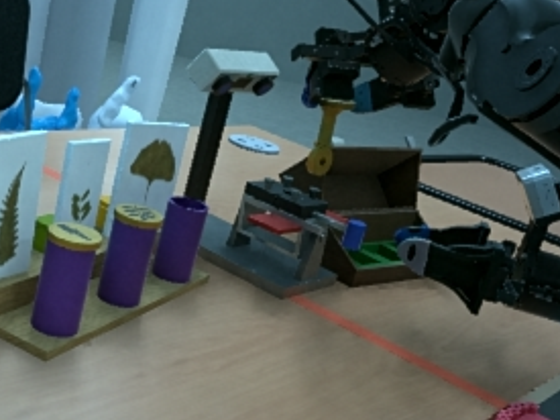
Which lies at a shorter distance from the camera: the white leaf card at (9, 188) or the ginkgo seal at (316, 153)?
Answer:
the white leaf card
Order the spot at (178, 406) and the machine at (269, 268) by distance to the camera: which is closest?
Answer:
the spot at (178, 406)
Work out whether the wooden stand at (96, 286) or the fern seal at (74, 237) is the more distant one.
Answer:
the wooden stand
how far between the ginkgo seal at (316, 153) and the wooden stand at (96, 286)
A rough figure will do.
Answer:
10 in
From this vantage point, how far off is the spot at (540, 363)? A rough figure will do.
Answer:
36 in
Assess if the spot at (53, 359) is at a larger distance from the camera than the spot at (135, 294). Return a boolean.
Answer:
false
Report the depth value at the spot at (19, 184). A rough figure will do.
Answer:
26 in
